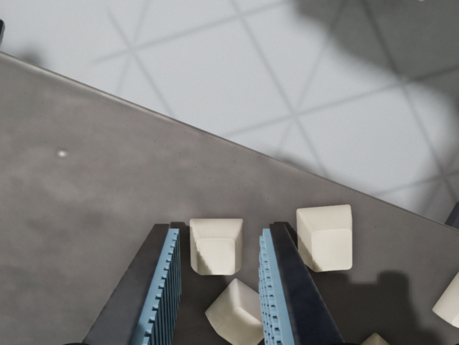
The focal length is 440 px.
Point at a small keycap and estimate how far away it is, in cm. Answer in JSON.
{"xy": [226, 238], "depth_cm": 14.0}
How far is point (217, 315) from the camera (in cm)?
15.2
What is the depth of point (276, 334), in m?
0.09
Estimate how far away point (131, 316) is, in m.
0.09
